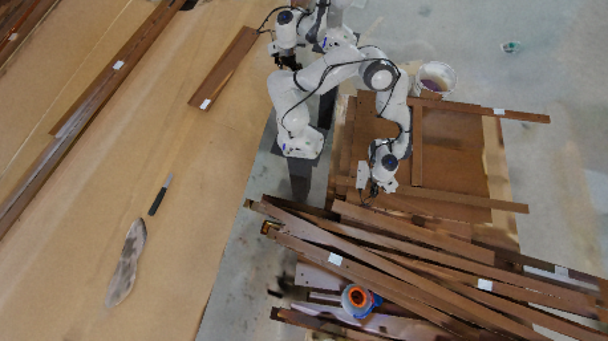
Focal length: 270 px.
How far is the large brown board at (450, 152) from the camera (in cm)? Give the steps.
Physical span: about 34.5 cm
Endpoints: (422, 152), (485, 154)
Span in the image = sqrt((485 - 422)^2 + (154 - 152)^2) = 63 px
Depth = focal length * physical span / span in the image = 270 * 34.5 / 63 = 147.9 cm
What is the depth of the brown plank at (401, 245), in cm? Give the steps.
Physical span: about 145.7 cm
Endpoints: (285, 212), (595, 302)
Span in the image = sqrt((595 - 285)^2 + (302 - 212)^2) = 323 px
Depth = focal length * physical span / span in the image = 270 * 145.7 / 323 = 121.8 cm
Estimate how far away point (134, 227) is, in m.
1.175
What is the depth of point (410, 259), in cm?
131.3
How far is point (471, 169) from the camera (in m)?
1.476
